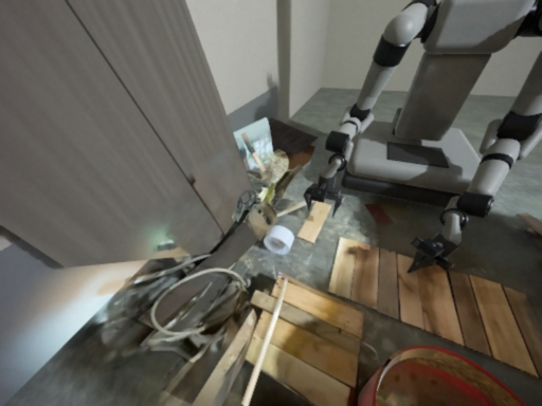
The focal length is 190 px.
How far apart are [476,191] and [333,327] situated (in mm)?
532

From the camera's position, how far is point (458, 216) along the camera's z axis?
52.6 cm

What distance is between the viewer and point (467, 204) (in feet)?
1.705

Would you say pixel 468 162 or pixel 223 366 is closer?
pixel 223 366

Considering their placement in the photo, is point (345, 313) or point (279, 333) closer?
point (279, 333)

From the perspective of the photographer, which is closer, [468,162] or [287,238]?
[287,238]

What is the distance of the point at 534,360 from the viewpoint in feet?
1.440

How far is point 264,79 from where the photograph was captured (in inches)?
43.57

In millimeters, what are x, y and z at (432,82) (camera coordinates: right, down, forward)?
(546, -406, 654)

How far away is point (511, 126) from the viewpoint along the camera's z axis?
549mm

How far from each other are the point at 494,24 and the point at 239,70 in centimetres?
84.1

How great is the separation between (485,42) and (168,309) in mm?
1115

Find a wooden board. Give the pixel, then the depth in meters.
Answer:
[324, 310], 0.477 meters

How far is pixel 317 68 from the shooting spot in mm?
2006

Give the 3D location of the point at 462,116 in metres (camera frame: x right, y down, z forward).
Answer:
(1.466, -0.662, 1.484)

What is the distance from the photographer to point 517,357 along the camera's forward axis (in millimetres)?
443

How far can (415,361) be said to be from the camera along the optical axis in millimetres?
332

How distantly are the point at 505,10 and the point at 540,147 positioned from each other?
1.138 metres
